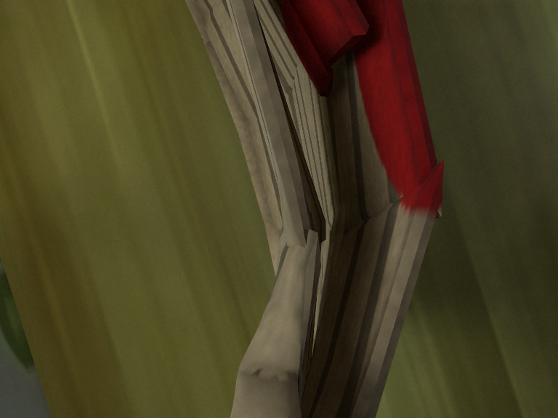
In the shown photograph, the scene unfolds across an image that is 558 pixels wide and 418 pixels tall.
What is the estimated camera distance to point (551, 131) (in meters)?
0.371

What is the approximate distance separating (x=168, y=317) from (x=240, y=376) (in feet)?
1.308

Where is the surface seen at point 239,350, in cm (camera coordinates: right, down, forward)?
(-2.9, 10.6, 47.0)

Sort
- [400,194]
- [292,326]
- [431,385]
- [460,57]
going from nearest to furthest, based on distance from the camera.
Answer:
1. [292,326]
2. [400,194]
3. [460,57]
4. [431,385]

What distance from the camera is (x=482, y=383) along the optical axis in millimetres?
403

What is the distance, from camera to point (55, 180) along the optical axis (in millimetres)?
519

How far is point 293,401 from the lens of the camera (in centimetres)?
10.0

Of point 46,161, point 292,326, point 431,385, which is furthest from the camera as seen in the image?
point 46,161

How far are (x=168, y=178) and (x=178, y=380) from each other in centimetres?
15.8

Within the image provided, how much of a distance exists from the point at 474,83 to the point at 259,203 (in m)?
0.150

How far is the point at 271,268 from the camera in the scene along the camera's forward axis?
452 mm

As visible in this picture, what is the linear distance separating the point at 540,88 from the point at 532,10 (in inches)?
1.79

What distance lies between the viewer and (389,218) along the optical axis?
136 millimetres

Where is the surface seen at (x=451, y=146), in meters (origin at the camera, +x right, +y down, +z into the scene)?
(0.107, -0.039, 0.394)

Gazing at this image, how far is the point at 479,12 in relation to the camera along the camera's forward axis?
1.242 feet

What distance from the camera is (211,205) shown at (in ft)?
1.525

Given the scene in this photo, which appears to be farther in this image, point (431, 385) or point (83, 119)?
point (83, 119)

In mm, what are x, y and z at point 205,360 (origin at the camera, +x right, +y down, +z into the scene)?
(-56, 116, 483)

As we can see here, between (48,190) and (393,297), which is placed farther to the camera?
(48,190)

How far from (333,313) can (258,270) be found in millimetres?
294

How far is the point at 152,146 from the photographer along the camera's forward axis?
479 millimetres

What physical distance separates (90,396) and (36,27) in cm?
30.7

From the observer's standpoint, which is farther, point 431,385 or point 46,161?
point 46,161
